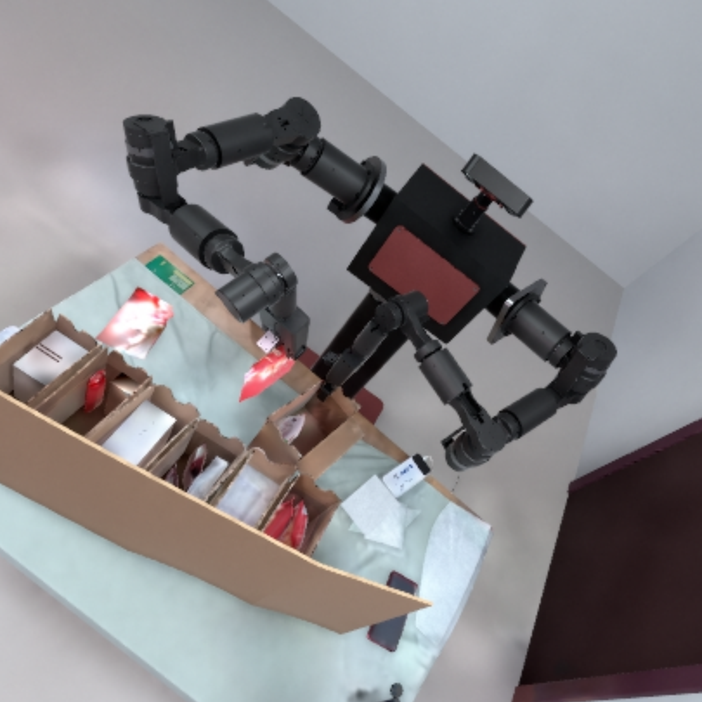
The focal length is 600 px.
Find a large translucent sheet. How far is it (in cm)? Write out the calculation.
Pixel: (444, 574)
Endpoints: (419, 629), (469, 511)
Size in pixels = sqrt((469 - 419)^2 + (629 - 511)^2) = 128 px
True size: about 34.7 cm
Distance from the camera = focal length * true size / size in pixels = 600 * 34.7 / 128 = 162.7 cm
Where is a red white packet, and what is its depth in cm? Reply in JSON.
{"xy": [137, 316], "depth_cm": 145.6}
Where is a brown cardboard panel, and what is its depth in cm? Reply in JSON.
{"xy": [285, 588], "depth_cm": 111.0}
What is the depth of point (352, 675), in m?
1.312
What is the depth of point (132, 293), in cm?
148.1
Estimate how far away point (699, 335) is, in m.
2.540
